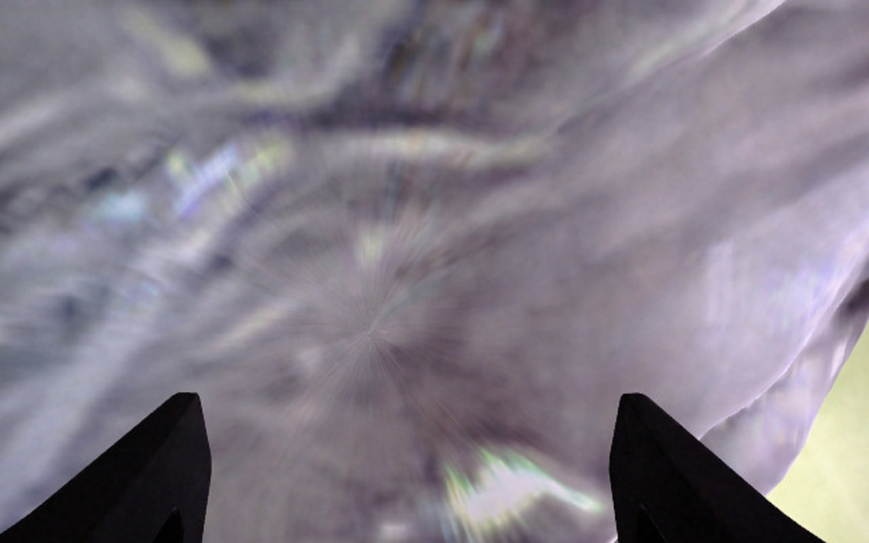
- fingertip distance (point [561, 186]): 49 mm
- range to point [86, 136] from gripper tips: 94 mm
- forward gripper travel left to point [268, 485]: 45 mm
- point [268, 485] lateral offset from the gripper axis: left: 32 mm
